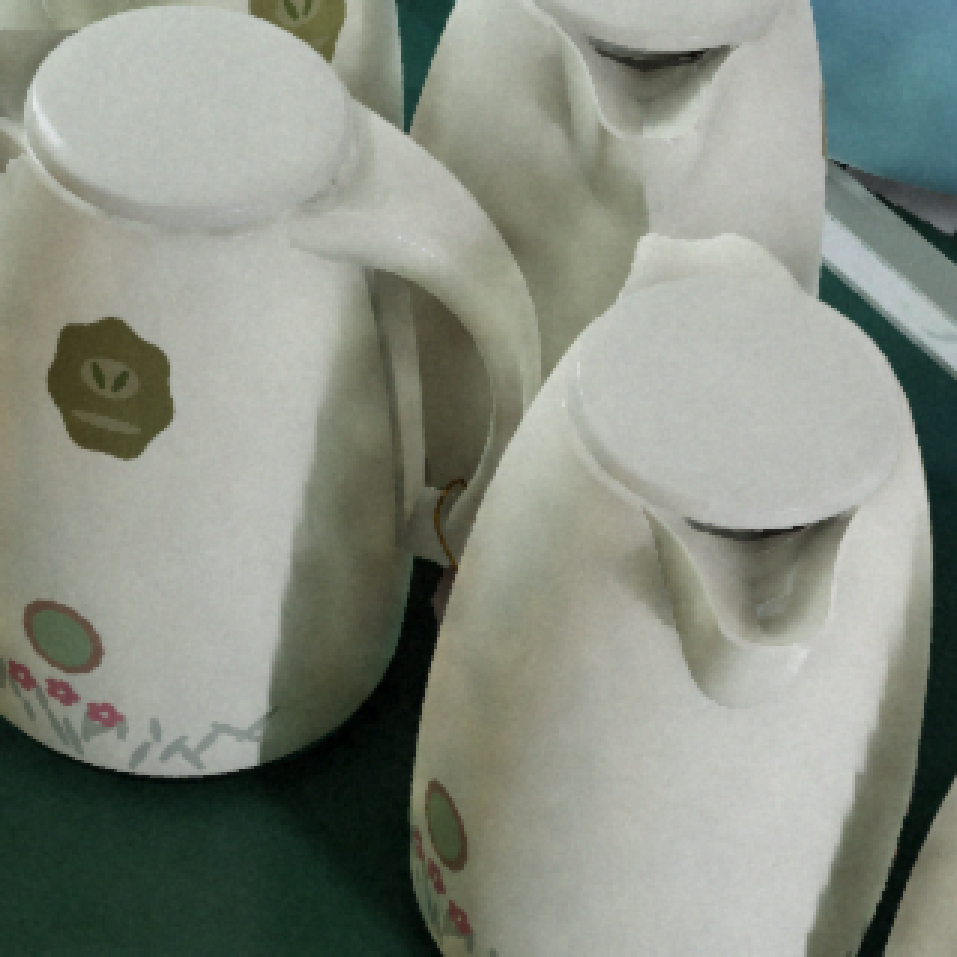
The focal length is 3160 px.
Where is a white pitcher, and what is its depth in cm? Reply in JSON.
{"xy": [644, 811], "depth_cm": 82.0}
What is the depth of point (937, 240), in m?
1.170
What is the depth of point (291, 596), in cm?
89.7
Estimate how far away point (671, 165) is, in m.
0.895
